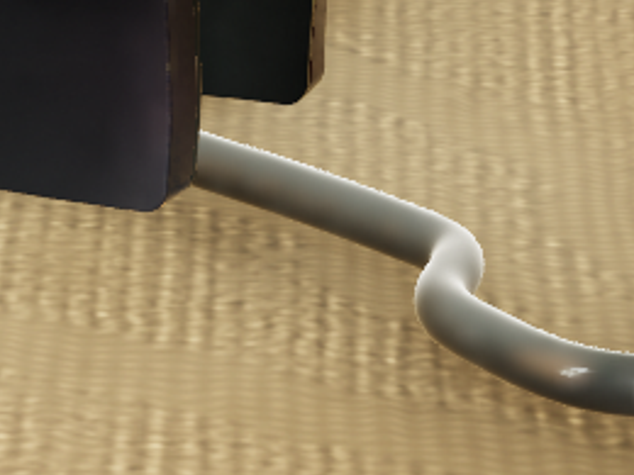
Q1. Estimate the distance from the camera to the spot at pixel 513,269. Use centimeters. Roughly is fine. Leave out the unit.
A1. 58

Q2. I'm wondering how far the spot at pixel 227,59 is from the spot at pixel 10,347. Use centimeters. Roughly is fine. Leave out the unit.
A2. 10

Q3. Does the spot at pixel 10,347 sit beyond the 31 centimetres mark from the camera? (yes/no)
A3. yes

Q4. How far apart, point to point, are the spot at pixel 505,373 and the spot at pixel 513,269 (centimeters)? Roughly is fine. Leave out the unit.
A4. 6

